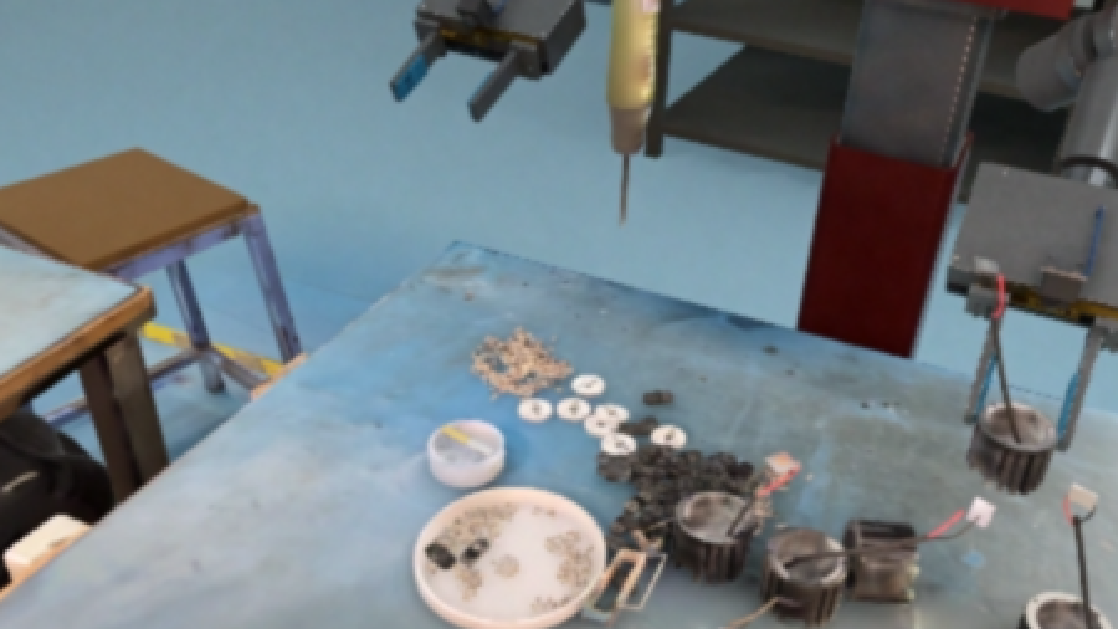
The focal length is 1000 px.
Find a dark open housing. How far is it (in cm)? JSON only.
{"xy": [999, 463], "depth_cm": 63.9}
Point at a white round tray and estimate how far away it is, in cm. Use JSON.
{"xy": [483, 612], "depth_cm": 59.7}
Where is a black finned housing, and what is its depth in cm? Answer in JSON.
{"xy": [1049, 627], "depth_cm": 60.7}
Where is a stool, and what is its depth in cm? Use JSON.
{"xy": [58, 215], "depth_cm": 143.1}
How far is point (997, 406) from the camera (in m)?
0.657
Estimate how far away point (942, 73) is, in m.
0.983
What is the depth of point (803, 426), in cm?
77.8
